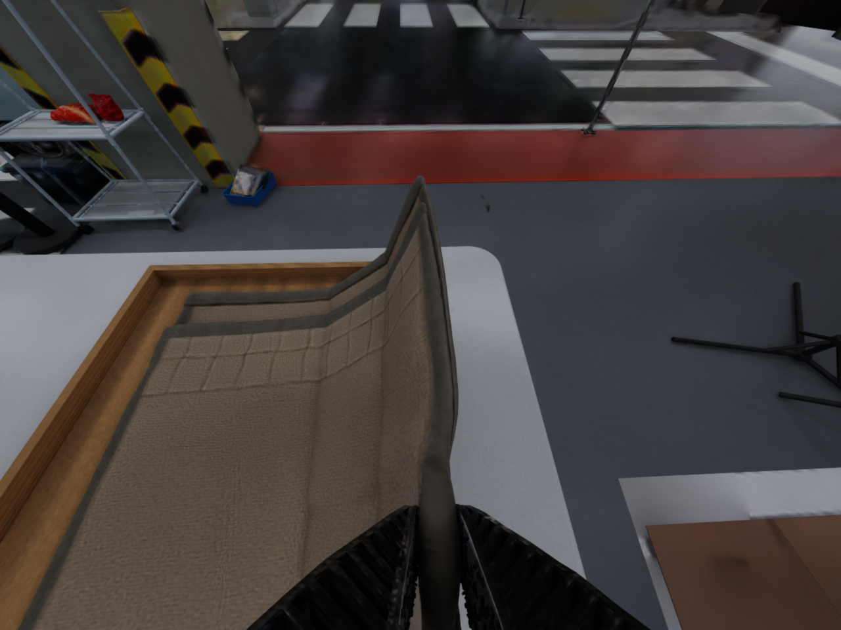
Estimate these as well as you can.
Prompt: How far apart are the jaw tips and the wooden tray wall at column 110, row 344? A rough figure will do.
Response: 0.36 meters

